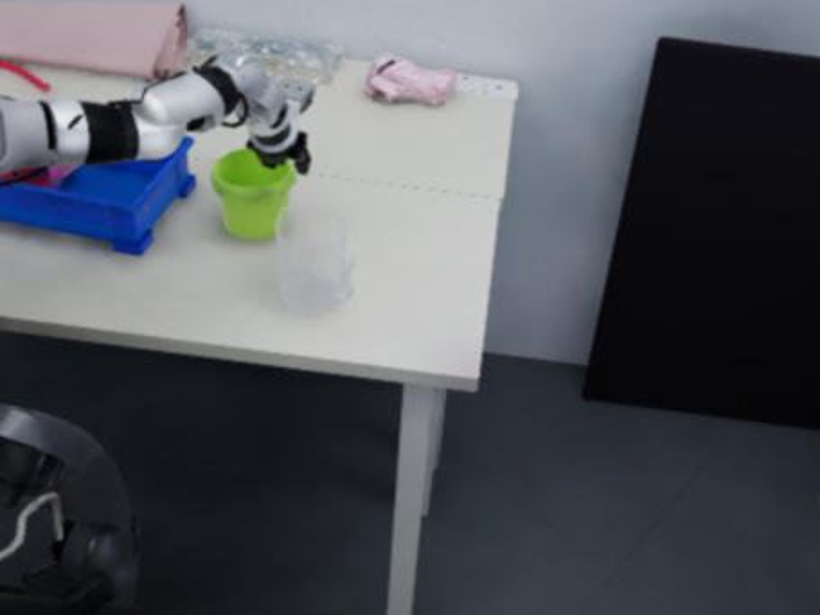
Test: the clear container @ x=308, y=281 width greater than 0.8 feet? Nope.
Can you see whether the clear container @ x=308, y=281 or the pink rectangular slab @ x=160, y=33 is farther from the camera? The pink rectangular slab.
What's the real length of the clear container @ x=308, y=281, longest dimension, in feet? 0.5 feet.
